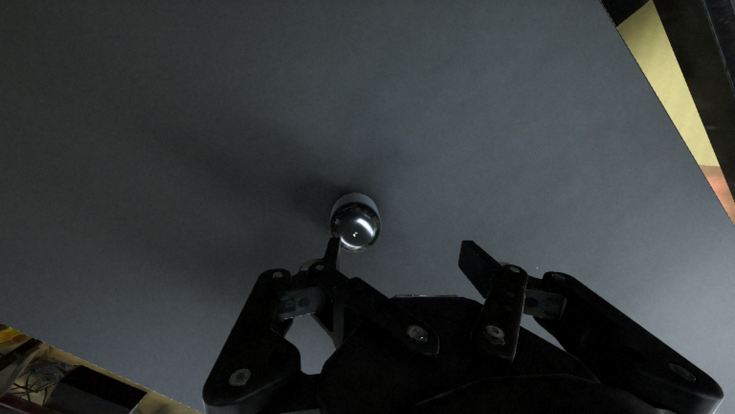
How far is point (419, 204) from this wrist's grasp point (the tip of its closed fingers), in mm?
97

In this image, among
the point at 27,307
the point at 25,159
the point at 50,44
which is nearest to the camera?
the point at 50,44

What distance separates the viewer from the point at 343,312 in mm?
90

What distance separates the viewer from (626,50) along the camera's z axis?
0.732 ft

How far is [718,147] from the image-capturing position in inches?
10.91

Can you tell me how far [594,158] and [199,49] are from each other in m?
0.420

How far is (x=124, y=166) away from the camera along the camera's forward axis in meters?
0.225

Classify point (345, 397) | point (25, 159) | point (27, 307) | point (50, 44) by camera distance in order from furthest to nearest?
point (27, 307) → point (25, 159) → point (50, 44) → point (345, 397)

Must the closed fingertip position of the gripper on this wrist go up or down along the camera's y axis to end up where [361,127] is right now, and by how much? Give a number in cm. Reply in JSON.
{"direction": "up", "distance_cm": 10.8}

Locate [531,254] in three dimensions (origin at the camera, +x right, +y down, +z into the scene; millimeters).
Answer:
(209, 60, 284)

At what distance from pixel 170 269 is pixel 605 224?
1.729 ft

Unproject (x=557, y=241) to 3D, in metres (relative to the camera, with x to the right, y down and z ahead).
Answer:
(0.239, 0.044, 0.282)

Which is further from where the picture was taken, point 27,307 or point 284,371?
point 27,307

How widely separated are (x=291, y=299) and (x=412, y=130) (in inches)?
7.68

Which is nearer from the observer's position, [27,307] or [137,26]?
[137,26]

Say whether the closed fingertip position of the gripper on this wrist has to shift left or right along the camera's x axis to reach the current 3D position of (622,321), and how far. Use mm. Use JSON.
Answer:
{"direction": "right", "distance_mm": 71}

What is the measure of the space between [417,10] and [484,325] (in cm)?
25.2

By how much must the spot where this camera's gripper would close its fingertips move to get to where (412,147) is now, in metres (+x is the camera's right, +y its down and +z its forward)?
(0.025, -0.091, 0.065)

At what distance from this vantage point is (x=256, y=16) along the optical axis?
0.645ft

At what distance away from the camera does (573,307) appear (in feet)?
0.356

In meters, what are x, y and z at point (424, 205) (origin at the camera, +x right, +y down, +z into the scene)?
(0.065, -0.002, 0.257)

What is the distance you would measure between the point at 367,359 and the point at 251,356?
34mm

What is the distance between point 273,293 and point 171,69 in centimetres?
24.1

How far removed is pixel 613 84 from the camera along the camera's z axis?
23.2cm

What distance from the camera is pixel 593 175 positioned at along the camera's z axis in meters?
0.259

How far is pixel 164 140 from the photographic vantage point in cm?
22.0

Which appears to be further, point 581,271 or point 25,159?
point 581,271
